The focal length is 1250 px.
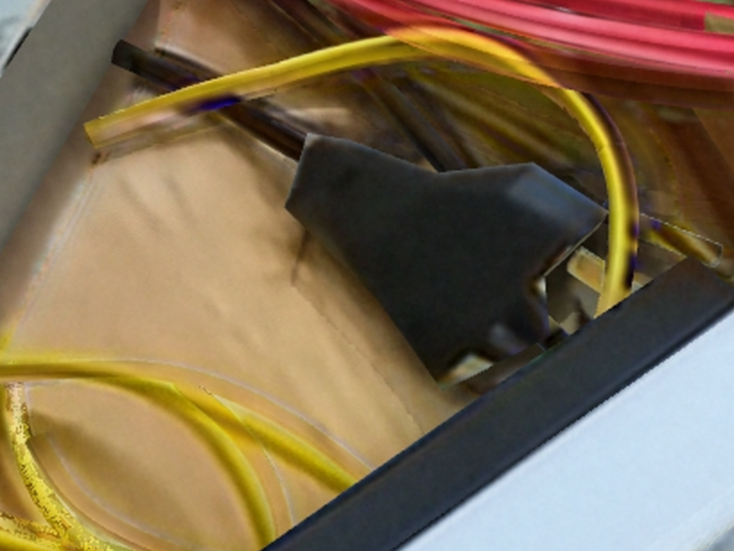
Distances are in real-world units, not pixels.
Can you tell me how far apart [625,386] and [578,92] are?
61mm

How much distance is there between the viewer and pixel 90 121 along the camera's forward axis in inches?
8.43

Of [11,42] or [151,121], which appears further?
[151,121]

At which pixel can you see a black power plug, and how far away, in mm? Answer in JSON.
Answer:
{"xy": [499, 244], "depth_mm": 194}

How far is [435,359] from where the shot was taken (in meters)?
0.19

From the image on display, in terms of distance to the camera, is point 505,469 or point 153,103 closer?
point 505,469

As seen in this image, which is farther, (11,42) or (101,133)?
(101,133)

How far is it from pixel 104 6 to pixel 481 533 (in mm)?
114

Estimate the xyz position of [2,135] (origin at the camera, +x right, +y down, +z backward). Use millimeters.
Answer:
(-55, -21, -192)

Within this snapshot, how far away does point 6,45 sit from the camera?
0.617 ft

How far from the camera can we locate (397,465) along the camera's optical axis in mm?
155

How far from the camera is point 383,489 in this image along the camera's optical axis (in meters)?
0.15

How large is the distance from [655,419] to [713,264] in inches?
2.14

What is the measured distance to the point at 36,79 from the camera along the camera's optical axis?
0.645 ft

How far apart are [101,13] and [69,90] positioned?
1.4cm

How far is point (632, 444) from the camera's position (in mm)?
153

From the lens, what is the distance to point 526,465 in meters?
0.15

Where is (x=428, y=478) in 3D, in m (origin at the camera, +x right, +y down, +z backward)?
(0.008, 0.025, -0.154)
